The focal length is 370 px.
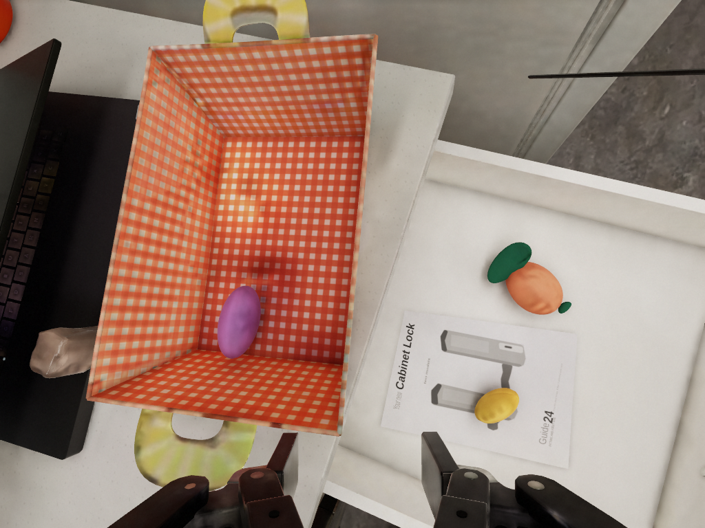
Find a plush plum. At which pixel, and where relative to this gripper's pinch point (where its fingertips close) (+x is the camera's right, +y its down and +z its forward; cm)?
[235, 311], offset (-9.7, -4.5, 13.3)

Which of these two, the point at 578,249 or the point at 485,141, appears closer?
the point at 578,249

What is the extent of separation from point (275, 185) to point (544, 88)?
1.092ft

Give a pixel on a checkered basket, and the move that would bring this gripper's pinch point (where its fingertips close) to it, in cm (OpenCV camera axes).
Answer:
[275, 157], offset (-7.9, -18.7, 19.7)

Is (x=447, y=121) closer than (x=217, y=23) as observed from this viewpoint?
No

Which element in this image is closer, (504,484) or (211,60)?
(211,60)

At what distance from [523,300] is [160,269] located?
37.2 centimetres

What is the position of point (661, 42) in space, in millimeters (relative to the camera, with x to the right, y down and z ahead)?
(958, -687, 1153)

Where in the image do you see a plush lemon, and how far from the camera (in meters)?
(501, 408), 0.403 meters

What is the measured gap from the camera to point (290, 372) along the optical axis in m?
0.303

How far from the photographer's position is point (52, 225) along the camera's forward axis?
1.238 ft

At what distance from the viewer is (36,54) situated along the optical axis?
0.308 meters

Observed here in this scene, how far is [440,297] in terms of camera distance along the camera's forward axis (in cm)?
47.8

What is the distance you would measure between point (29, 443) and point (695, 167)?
1572mm

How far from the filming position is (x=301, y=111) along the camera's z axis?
0.327 meters

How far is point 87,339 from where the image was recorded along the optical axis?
0.287 meters

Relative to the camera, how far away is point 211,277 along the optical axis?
35.7 cm

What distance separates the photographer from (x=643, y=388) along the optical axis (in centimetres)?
42.6

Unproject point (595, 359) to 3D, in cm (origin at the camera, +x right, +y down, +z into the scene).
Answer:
(28.6, 11.3, 43.8)

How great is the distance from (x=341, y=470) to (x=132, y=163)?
0.365 metres
